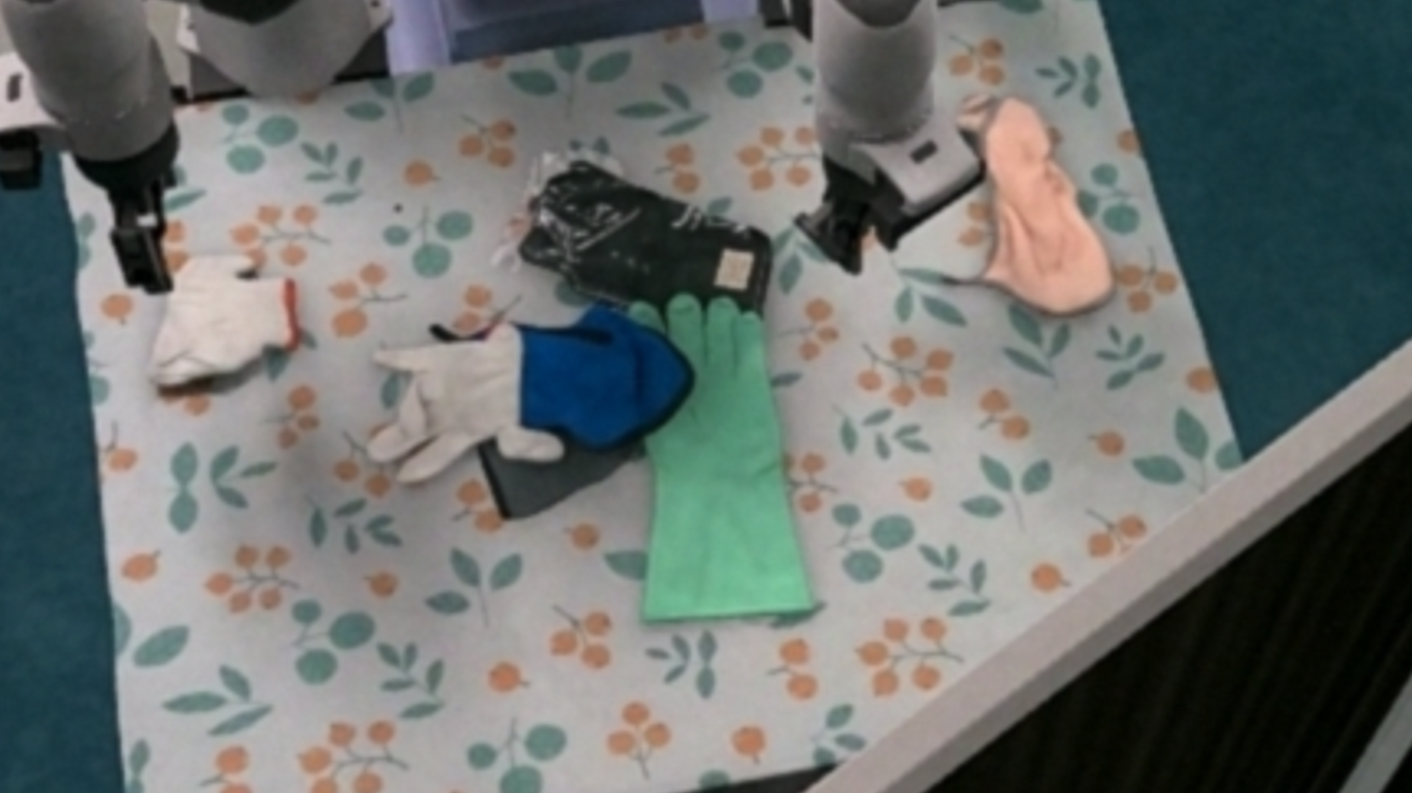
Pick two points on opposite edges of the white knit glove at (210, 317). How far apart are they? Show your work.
Physical span ~ 10.5 cm
Edge pixels: (164, 323), (294, 307)
Span in pixels = sqrt((294 - 164)**2 + (323 - 307)**2) = 131 px
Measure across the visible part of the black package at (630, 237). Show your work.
Physical span ~ 22.3 cm
Edge pixels: (522, 200), (767, 285)
Span in pixels = sqrt((767 - 522)**2 + (285 - 200)**2) = 259 px
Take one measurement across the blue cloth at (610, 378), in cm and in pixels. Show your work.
Physical span ~ 14.1 cm
Edge pixels: (521, 390), (694, 367)
Span in pixels = sqrt((694 - 521)**2 + (390 - 367)**2) = 175 px
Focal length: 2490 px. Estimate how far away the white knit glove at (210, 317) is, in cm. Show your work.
Distance from the camera = focal length * physical span / span in pixels = 2490 * 10.5 / 131 = 199.6 cm
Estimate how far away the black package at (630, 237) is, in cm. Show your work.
Distance from the camera = focal length * physical span / span in pixels = 2490 * 22.3 / 259 = 214.4 cm
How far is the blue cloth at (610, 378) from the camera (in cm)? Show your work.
Distance from the camera = focal length * physical span / span in pixels = 2490 * 14.1 / 175 = 200.6 cm
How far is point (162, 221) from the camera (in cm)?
176.8
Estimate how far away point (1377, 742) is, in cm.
144.0
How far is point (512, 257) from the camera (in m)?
2.07
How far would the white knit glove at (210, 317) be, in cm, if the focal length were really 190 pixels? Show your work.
Distance from the camera = focal length * physical span / span in pixels = 190 * 10.5 / 131 = 15.2 cm
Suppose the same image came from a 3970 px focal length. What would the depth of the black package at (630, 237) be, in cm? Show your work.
Distance from the camera = focal length * physical span / span in pixels = 3970 * 22.3 / 259 = 341.8 cm
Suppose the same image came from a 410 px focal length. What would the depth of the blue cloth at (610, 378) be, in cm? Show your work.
Distance from the camera = focal length * physical span / span in pixels = 410 * 14.1 / 175 = 33.0 cm
